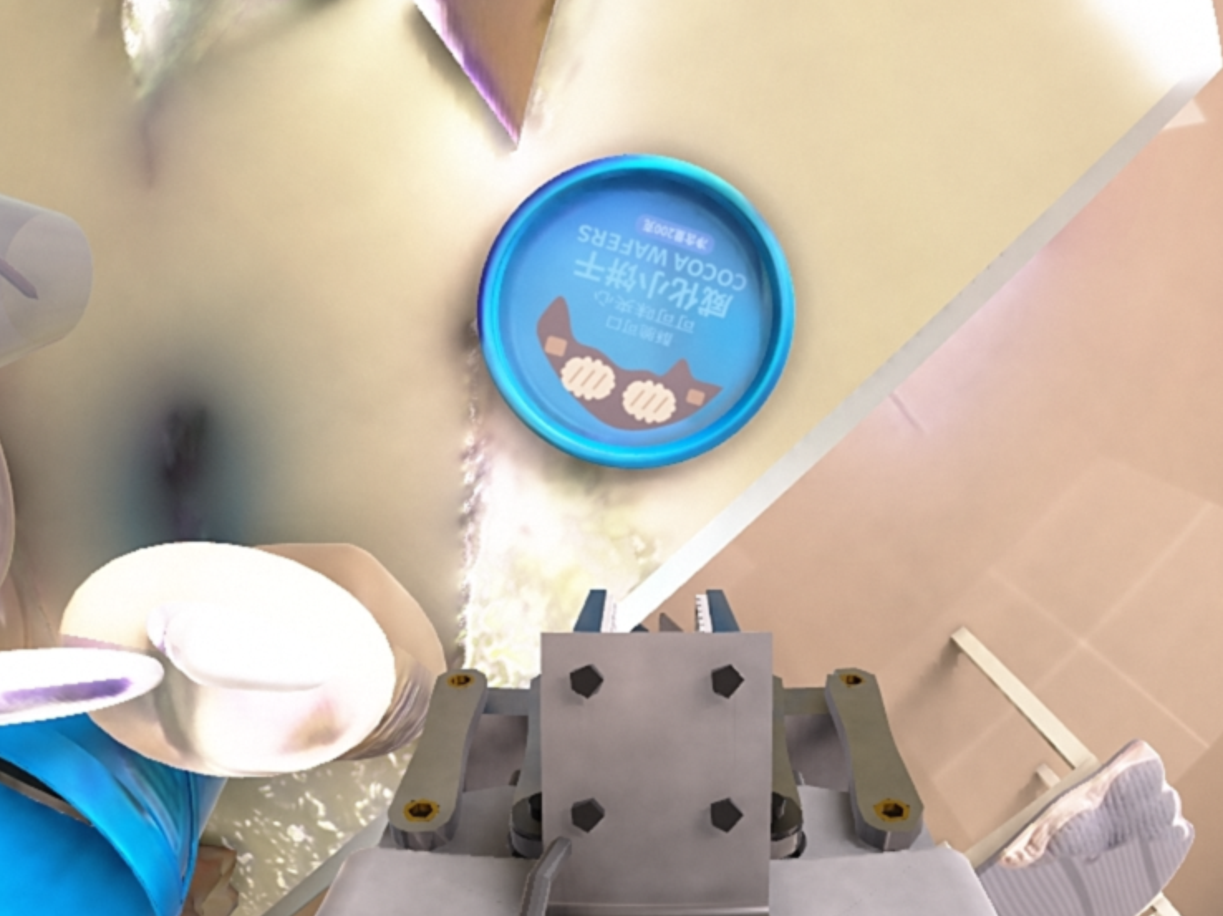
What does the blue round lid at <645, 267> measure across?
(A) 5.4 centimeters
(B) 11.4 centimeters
B
